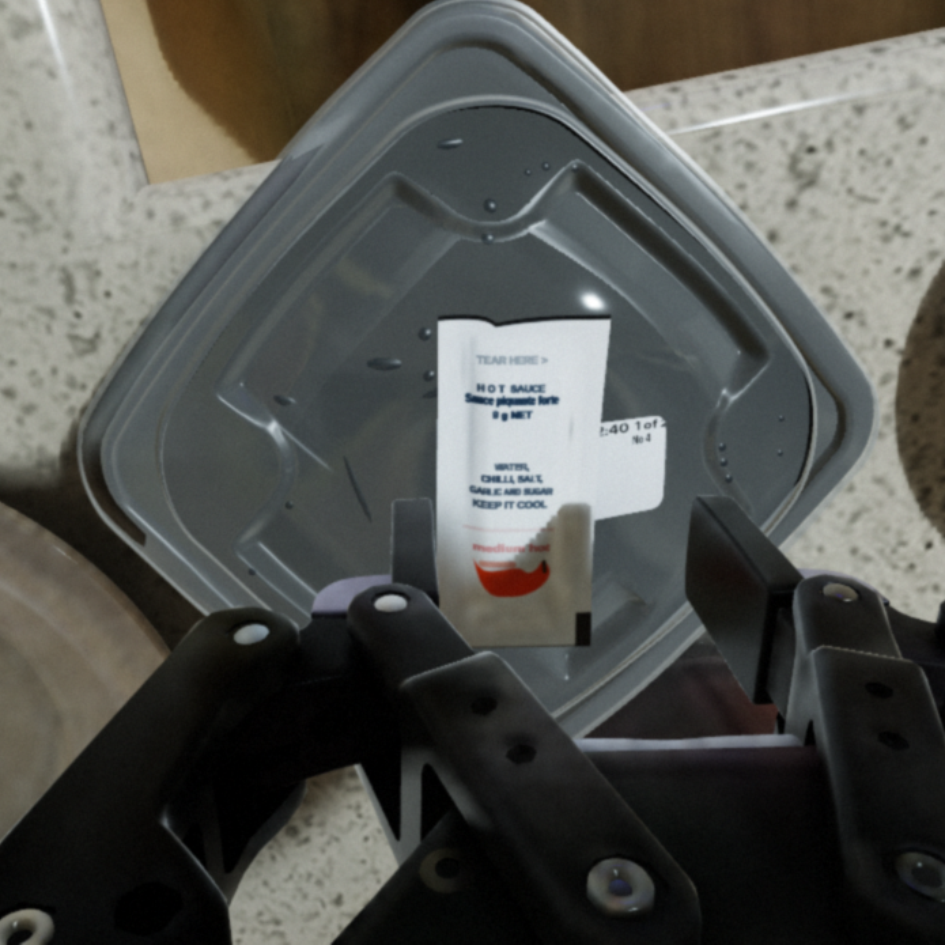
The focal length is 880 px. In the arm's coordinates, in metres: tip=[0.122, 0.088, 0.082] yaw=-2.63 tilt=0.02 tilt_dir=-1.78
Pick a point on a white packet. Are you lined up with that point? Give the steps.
White packet: at (486, 535)
Spot straight below the gripper: (527, 478)
Error right in the image ≈ -0.009 m
Error up in the image ≈ -0.014 m
Image right, in the arm's axes = (cos(yaw), sin(yaw)) = (cos(-2.63), sin(-2.63)) = (-0.872, -0.490)
Image up, in the arm's axes = (-sin(yaw), cos(yaw)) = (0.490, -0.872)
Move = error right · image right + error up · image up = -0.009 · (-0.872, -0.490) + (-0.014) · (0.490, -0.872) = (0.001, 0.017) m
New position = tip + move = (0.122, 0.088) + (0.001, 0.017) = (0.123, 0.105) m
Length of the move = √(0.001² + 0.017²) = 0.017 m
Lined up (within 0.02 m)? 0.017 < 0.02, so yes
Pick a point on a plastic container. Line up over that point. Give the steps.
Plastic container: at (118, 390)
Spot straight below the gripper: (527, 478)
Error right in the image ≈ -0.095 m
Error up in the image ≈ 0.018 m
Image right, in the arm's axes = (cos(yaw), sin(yaw)) = (cos(-2.63), sin(-2.63)) = (-0.872, -0.490)
Image up, in the arm's axes = (-sin(yaw), cos(yaw)) = (0.490, -0.872)
Move = error right · image right + error up · image up = -0.095 · (-0.872, -0.490) + 0.018 · (0.490, -0.872) = (0.092, 0.031) m
New position = tip + move = (0.122, 0.088) + (0.092, 0.031) = (0.214, 0.119) m
Length of the move = √(0.092² + 0.031²) = 0.097 m
Lined up before moving (within 0.02 m)? 0.097 ≥ 0.02, so no
